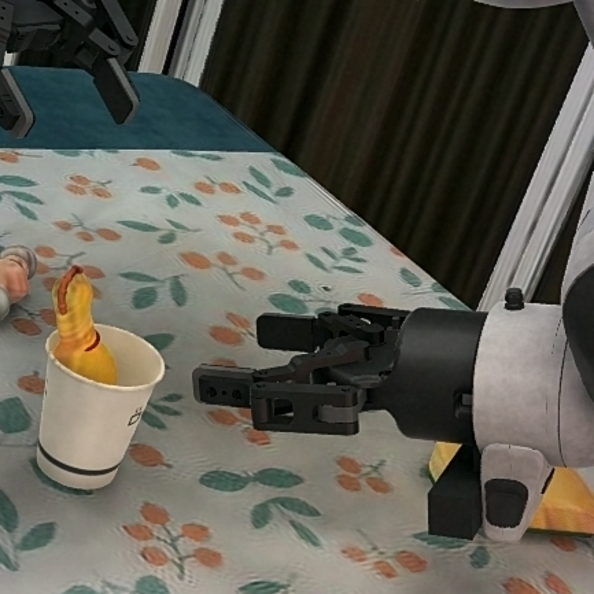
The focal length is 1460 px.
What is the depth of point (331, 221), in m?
1.42
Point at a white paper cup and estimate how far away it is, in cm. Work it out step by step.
Pixel: (104, 420)
Endpoints: (42, 402), (143, 410)
Span in the image = sqrt((143 - 42)^2 + (410 - 402)^2) = 101 px
True span ≈ 6.3 cm
Distance from the camera = focal length * true span / span in the image = 1460 * 6.3 / 101 = 91.1 cm
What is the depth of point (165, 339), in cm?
112.4
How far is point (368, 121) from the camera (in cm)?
154.3
